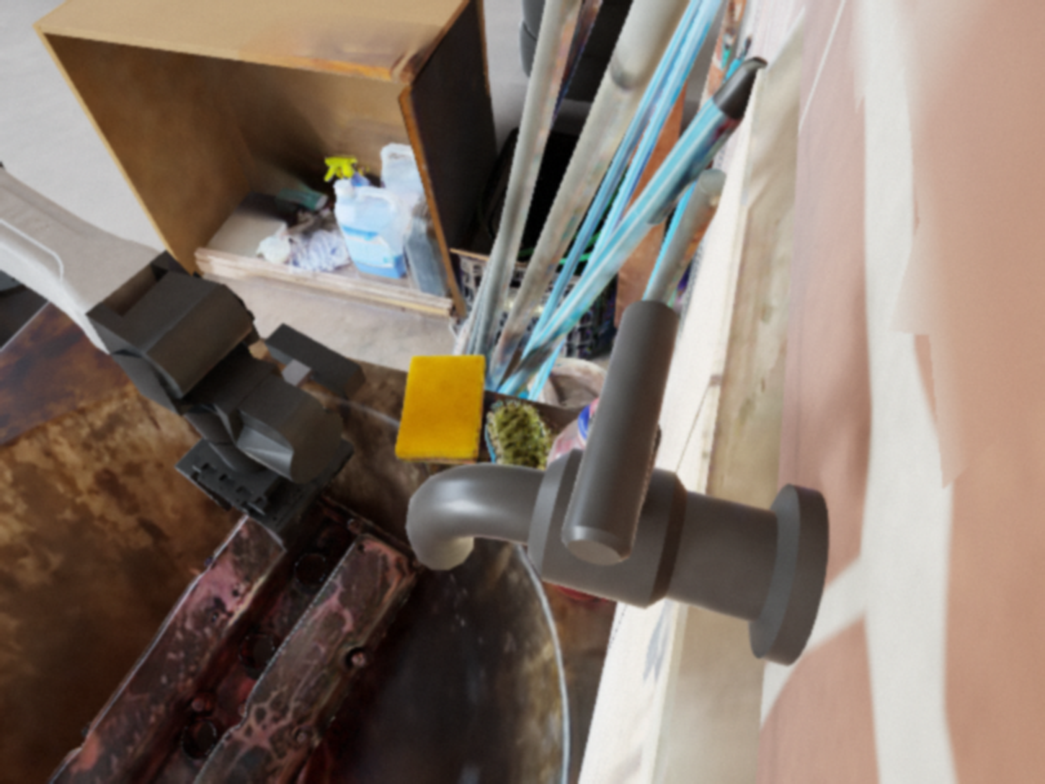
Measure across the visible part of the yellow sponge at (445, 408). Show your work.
Actual size ≈ 7.5 cm
Opposite edges: (403, 405), (483, 411)
Apparent size = sqrt((483 - 403)^2 + (411 - 405)^2) = 80 px
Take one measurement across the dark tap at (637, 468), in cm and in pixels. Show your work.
Actual size ≈ 5.4 cm
Opposite edges: (602, 597), (679, 318)
Apparent size = sqrt((679 - 602)^2 + (597 - 318)^2) = 289 px
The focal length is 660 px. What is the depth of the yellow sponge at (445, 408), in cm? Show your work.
Depth = focal length * actual size / apparent size = 660 * 7.5 / 80 = 61.9 cm
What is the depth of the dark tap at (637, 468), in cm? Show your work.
Depth = focal length * actual size / apparent size = 660 * 5.4 / 289 = 12.3 cm
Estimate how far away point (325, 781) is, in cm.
70.4
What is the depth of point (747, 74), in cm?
40.0
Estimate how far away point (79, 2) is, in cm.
144.5
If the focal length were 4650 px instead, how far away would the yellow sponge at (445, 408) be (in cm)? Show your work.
Depth = focal length * actual size / apparent size = 4650 * 7.5 / 80 = 435.9 cm
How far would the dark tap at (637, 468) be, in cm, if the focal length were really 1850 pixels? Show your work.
Depth = focal length * actual size / apparent size = 1850 * 5.4 / 289 = 34.6 cm
